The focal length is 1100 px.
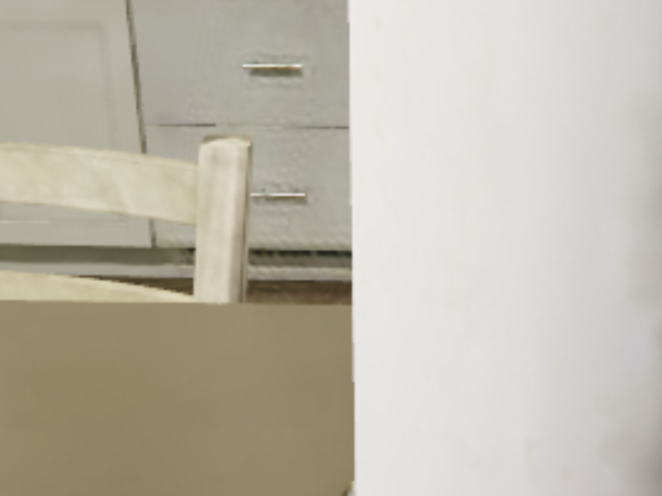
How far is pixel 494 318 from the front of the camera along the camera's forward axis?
0.912 feet

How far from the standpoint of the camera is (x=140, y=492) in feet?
1.50

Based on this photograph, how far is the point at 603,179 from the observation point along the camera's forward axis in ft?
0.84

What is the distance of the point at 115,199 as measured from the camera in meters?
0.81

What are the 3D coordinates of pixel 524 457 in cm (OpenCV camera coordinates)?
(5.2, 5.6, 29.0)

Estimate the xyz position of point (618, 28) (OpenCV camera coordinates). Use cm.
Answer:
(6.3, -4.8, 24.1)

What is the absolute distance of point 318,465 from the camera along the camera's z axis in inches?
18.57

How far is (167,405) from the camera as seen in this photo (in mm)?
520

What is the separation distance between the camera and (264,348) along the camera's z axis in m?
0.57

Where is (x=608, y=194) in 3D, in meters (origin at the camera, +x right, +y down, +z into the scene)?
(0.065, -0.012, 0.256)

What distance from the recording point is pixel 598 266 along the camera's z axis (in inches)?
10.37

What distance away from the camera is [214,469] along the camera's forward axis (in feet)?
1.54
